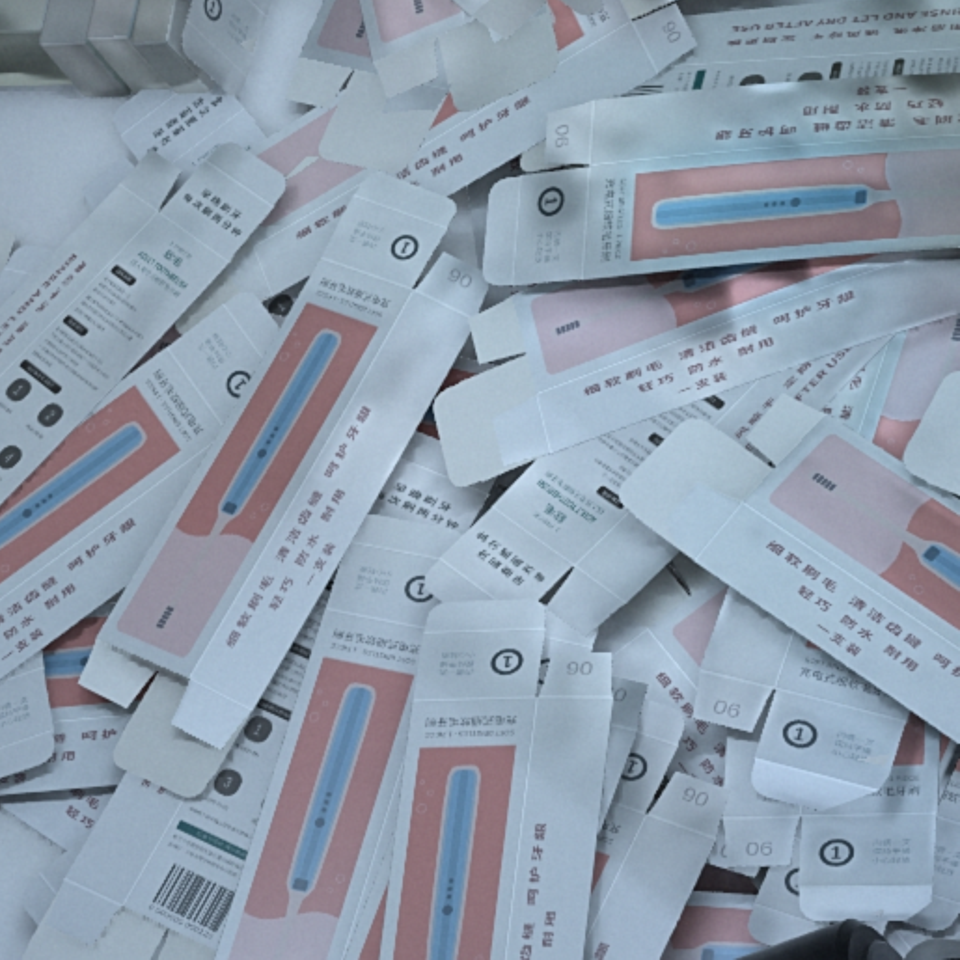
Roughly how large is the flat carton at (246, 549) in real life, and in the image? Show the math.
True size ≈ 24.9 cm
Endpoints: (120, 767), (451, 199)
Size in pixels = sqrt((451 - 120)^2 + (767 - 199)^2) = 657 px
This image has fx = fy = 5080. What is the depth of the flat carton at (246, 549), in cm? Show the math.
Distance from the camera = focal length * true size / size in pixels = 5080 * 24.9 / 657 = 192.5 cm
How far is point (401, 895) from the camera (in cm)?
177.0
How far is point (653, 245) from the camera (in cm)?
186.4
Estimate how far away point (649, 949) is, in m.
1.74
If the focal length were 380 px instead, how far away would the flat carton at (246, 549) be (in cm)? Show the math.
Distance from the camera = focal length * true size / size in pixels = 380 * 24.9 / 657 = 14.4 cm
